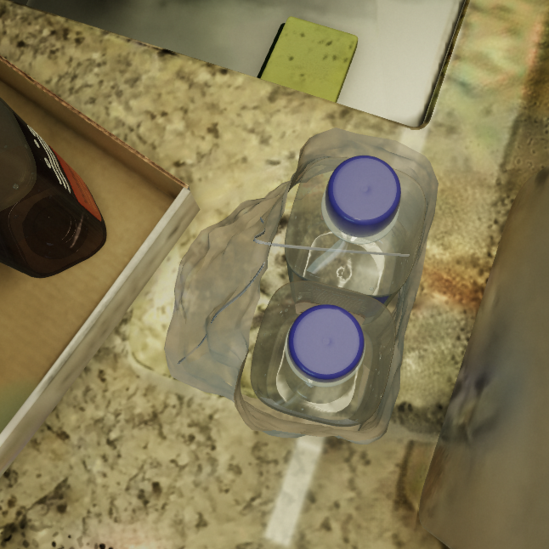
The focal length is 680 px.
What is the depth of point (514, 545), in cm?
28.2
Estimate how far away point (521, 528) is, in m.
0.282
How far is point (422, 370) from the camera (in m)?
0.434
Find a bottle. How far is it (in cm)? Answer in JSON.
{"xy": [319, 351], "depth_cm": 25.8}
